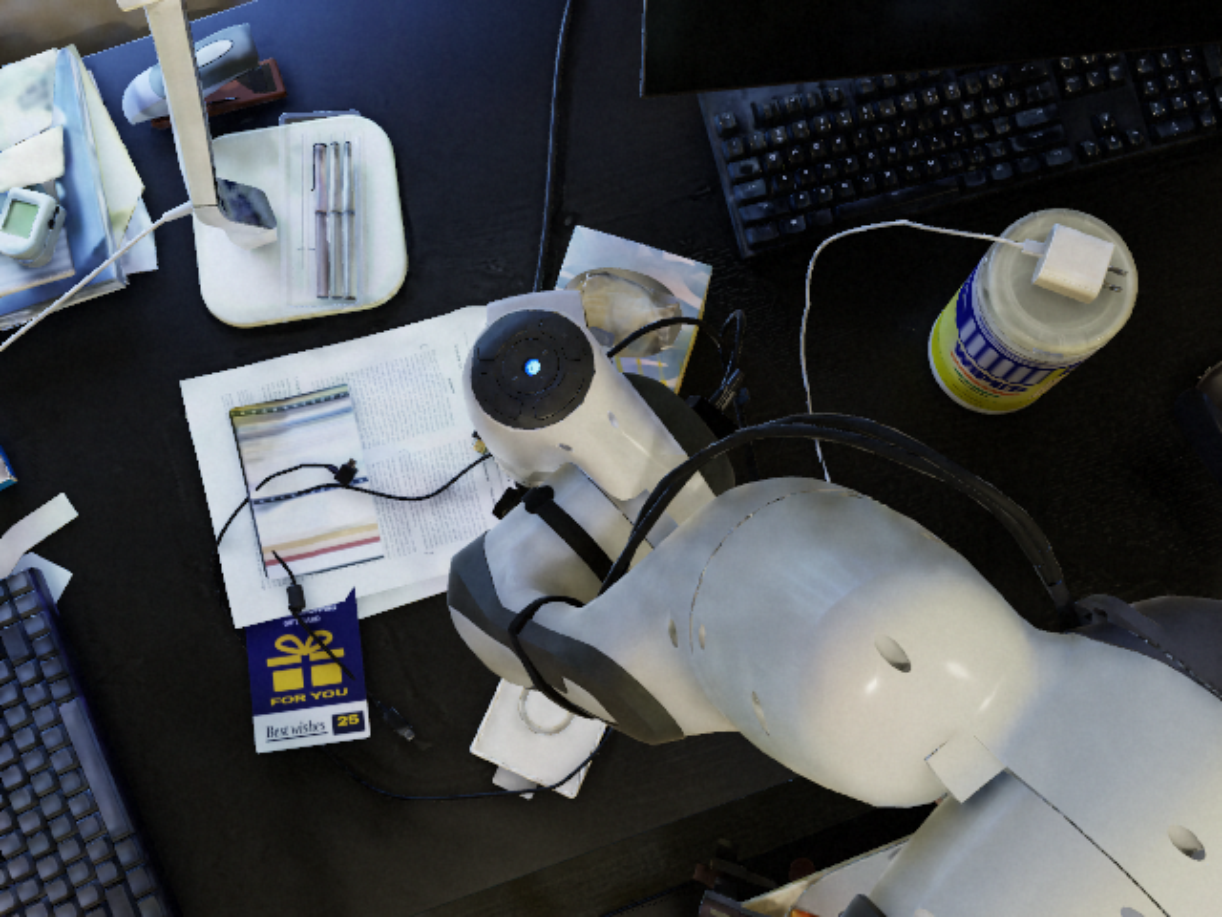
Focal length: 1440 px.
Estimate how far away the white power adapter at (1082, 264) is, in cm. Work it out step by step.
True span ≈ 4.4 cm
Edge pixels: (1071, 297), (1093, 236)
Span in the image = √((1093 - 1071)² + (297 - 236)²) = 65 px
Distance from the camera = focal length × true span / span in the image = 1440 × 4.4 / 65 = 97.5 cm
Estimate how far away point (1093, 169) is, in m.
1.23
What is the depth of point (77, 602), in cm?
119.0
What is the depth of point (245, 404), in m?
1.21
